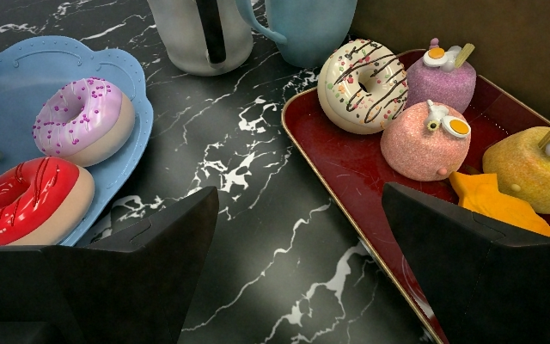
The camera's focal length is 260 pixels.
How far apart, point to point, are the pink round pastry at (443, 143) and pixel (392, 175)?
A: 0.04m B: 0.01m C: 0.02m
A
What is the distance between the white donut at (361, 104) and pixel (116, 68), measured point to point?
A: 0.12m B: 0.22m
B
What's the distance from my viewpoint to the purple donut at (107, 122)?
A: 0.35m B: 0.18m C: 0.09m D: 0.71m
B
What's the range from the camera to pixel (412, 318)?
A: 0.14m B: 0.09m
A
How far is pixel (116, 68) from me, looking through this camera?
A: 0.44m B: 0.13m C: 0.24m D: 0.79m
C
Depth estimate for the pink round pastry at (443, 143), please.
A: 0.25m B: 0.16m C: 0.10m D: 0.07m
B
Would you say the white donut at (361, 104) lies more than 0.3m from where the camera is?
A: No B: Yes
A
